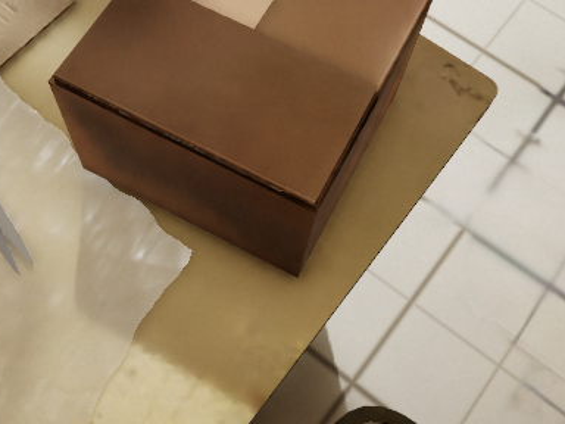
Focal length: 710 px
The beige sheet seen at column 8, row 320 is how far from the camera, in m?
Around 0.626 metres
Given 0.3 metres, is the surface at column 286, row 187 nearer the camera than that? Yes or no?
No
Depth of the brown cardboard box seen at column 209, row 74 from the viewer, in m?
Around 0.557 metres
Where along the depth axis is the surface at column 247, row 109, counting from the camera, in m?
Around 0.547 metres
What's the distance to the surface at column 296, row 220 from the camera position, in m?
Around 0.550 metres
Range to the surface at column 290, row 5, in m?
Around 0.596 metres
